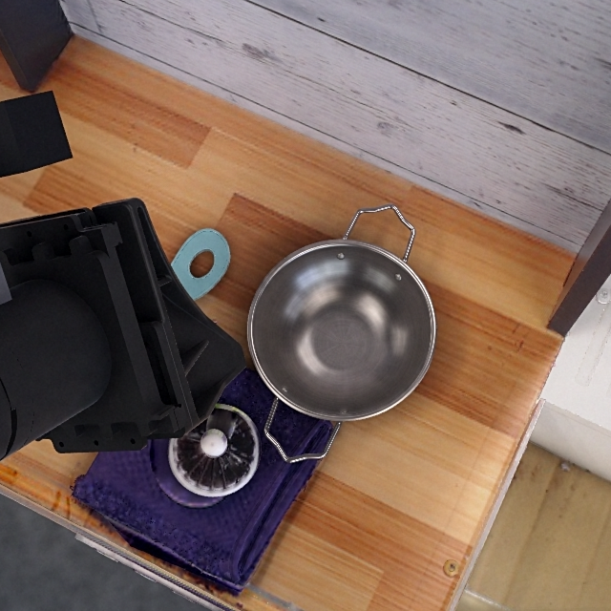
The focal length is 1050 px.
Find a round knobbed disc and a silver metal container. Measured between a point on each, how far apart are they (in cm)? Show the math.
Round knobbed disc: pixel (207, 459), depth ≈ 53.0 cm
Silver metal container: pixel (327, 297), depth ≈ 57.7 cm
Offset in the image plane ≈ 10.2 cm
Depth offset = 57.7 - 53.0 = 4.7 cm
Straight-line distance = sqrt(offset in the image plane^2 + depth offset^2) = sqrt(10.2^2 + 4.7^2) = 11.2 cm
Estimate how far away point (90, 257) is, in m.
0.41
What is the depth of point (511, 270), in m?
0.59
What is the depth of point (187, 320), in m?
0.47
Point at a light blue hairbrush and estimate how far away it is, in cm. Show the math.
Position in the image: (199, 242)
Opposite edges: (183, 243), (219, 279)
Size in pixels = sqrt((219 - 183)^2 + (279 - 243)^2) = 51 px
Actual size ≈ 3.0 cm
Distance = focal length * actual size / size in pixels = 1050 * 3.0 / 51 = 61.8 cm
